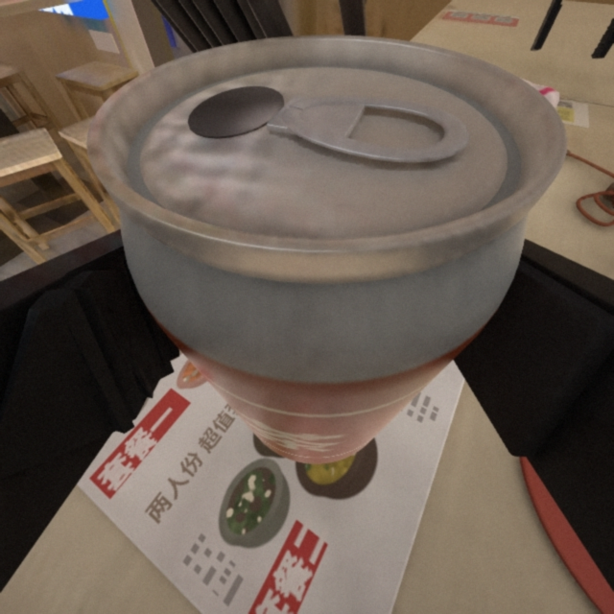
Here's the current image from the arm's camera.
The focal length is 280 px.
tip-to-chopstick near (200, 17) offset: 4.2 centimeters left, 6.7 centimeters up and 6.0 centimeters forward
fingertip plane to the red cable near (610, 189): 27.7 centimeters
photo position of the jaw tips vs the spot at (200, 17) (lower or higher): lower
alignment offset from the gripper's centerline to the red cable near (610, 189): 32.8 centimeters right and 1.8 centimeters down
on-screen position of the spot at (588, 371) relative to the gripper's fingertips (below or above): below
